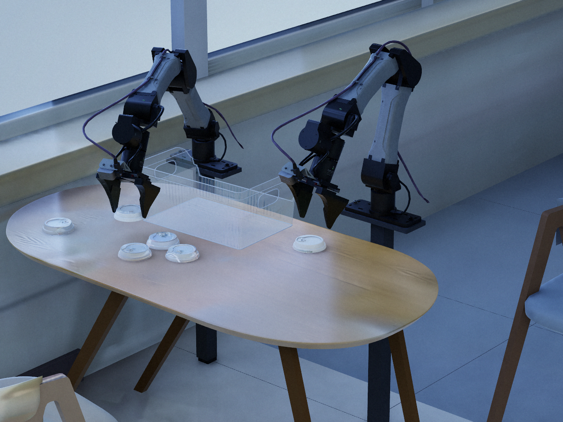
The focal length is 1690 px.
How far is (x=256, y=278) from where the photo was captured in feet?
12.869

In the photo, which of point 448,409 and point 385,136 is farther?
point 448,409

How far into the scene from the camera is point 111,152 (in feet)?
15.162

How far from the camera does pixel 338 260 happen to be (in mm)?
4023

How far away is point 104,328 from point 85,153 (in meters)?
0.632

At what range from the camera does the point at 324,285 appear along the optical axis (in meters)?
3.886

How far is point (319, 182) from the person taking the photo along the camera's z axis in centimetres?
396.2

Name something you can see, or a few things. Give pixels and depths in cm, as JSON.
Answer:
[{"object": "clear bin", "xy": [238, 217], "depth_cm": 404.7}, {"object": "white lid", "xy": [314, 241], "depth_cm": 409.0}, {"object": "chair", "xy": [536, 301], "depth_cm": 421.7}, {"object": "cup lid", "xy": [131, 210], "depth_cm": 413.1}]

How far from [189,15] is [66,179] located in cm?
78.0

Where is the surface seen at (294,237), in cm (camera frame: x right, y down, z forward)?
(3.2, 6.4, 416.3)

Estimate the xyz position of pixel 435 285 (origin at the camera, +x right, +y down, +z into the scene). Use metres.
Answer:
(0.354, 0.171, 3.881)

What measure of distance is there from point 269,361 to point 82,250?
0.952m

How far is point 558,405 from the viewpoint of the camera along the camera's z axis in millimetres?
4595

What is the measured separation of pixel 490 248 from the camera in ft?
18.524

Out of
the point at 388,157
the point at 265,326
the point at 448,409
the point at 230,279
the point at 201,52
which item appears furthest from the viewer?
the point at 201,52

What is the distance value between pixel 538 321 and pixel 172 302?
96.5cm

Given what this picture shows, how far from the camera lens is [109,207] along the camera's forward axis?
436.0 centimetres

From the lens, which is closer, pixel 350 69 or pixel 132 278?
pixel 132 278
